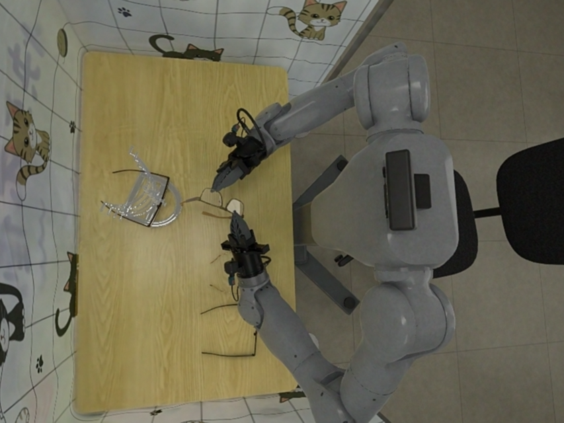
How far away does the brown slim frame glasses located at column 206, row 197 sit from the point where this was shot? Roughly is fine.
80cm.

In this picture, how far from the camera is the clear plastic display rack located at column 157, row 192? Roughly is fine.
81cm.

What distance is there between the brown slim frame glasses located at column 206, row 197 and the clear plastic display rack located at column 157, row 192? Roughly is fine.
12cm.

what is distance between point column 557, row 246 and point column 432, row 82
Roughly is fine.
128cm.

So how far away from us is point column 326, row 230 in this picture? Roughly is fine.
83cm.

